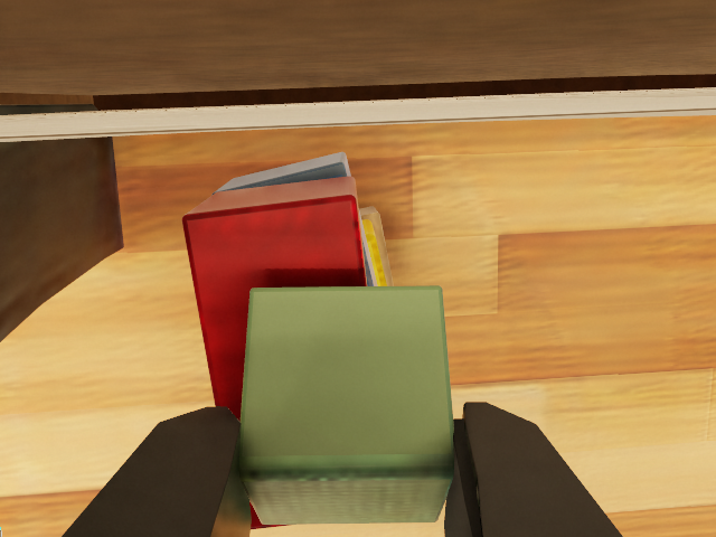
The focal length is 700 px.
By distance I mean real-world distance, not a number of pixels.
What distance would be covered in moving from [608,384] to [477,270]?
0.07m

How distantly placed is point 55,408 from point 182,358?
50 mm

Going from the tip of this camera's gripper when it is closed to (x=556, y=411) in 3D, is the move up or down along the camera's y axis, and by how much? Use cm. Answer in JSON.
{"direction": "down", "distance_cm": 2.8}

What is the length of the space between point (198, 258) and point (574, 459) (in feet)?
0.70

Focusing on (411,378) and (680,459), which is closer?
(411,378)

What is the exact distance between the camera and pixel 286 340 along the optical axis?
10.1cm

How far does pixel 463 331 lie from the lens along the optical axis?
0.861ft

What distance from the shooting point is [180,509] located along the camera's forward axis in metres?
0.08

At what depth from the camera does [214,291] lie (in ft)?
0.39

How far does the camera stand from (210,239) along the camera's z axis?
0.12 m

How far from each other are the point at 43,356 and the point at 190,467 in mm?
190

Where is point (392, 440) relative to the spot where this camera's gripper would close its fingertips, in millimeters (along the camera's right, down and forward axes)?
(6, -5, -11)

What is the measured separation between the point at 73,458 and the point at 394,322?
20.4 centimetres

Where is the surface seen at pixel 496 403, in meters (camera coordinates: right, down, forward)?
(0.054, 0.052, 0.270)

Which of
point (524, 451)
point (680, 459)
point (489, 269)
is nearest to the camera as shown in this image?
point (524, 451)

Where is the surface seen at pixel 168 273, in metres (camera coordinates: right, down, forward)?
(-0.067, 0.002, 0.248)

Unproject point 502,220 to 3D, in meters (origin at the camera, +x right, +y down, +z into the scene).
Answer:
(0.053, -0.017, 0.254)

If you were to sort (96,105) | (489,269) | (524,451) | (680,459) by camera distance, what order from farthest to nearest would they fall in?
(680,459) > (489,269) > (96,105) > (524,451)

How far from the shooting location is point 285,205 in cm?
11.5

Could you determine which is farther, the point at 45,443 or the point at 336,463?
the point at 45,443

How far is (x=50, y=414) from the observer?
0.26m

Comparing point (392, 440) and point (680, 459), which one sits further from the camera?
point (680, 459)

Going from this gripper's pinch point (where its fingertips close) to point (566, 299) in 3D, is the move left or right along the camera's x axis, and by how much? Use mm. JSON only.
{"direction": "right", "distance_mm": 80}

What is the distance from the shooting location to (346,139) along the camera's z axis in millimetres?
242

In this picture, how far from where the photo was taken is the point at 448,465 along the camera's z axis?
0.09 meters

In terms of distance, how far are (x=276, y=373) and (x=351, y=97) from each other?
6.25 inches

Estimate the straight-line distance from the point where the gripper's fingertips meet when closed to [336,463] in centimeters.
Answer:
1.2
